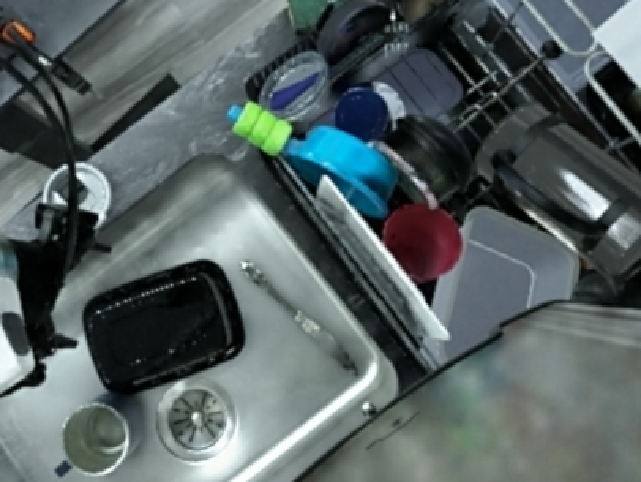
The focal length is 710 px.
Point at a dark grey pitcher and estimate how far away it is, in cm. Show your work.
Location: (597, 217)
Endpoints: (549, 232), (613, 159)
Size in pixels = √((613 - 549)² + (232 - 159)²) = 97 px
Real size ≈ 9.2 cm
Depth = focal length · real size / size in pixels = 710 · 9.2 / 97 = 67.3 cm
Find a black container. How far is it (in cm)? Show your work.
Location: (163, 308)
Endpoints: (88, 352), (238, 302)
Size in pixels = √((238 - 88)² + (352 - 302)²) = 158 px
Real size ≈ 23.1 cm
Depth = focal length · real size / size in pixels = 710 · 23.1 / 158 = 103.8 cm
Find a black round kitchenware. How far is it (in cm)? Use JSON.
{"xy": [434, 144], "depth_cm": 68.1}
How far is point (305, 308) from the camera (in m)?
1.02
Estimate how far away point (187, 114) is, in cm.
92.7
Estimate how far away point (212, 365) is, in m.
1.02
